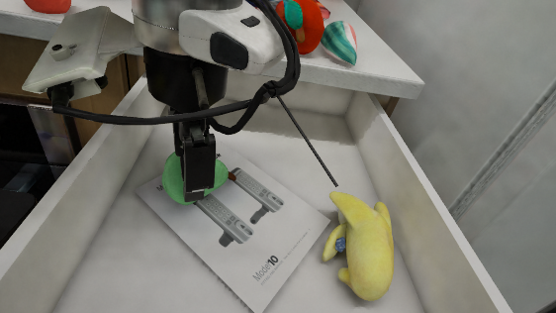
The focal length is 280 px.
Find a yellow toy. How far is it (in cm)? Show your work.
Pixel: (368, 279)
Endpoints: (354, 293), (365, 203)
Span in pixels = √((365 − 354)² + (293 − 203)²) = 91 px
Real span ≈ 9.7 cm
Distance from the camera = focal length × real span / span in pixels = 280 × 9.7 / 91 = 29.8 cm
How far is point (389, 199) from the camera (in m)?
0.403
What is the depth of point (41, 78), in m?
0.162
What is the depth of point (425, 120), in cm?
52.5
